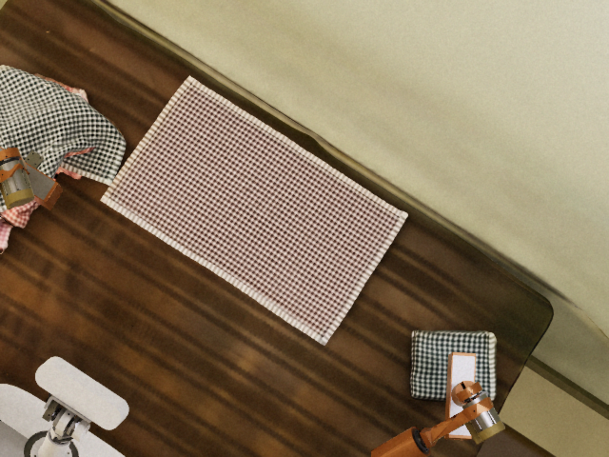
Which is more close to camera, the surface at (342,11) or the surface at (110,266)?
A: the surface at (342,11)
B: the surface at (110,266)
A
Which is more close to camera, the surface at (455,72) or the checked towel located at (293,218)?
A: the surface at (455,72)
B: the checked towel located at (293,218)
A
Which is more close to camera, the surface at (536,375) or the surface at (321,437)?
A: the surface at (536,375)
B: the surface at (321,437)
B
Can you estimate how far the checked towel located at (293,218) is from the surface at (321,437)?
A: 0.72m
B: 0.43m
B
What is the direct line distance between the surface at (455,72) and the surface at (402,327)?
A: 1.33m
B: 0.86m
B
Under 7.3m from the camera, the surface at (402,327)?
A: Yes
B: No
A
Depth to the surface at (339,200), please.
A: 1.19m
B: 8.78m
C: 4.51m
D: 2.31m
C
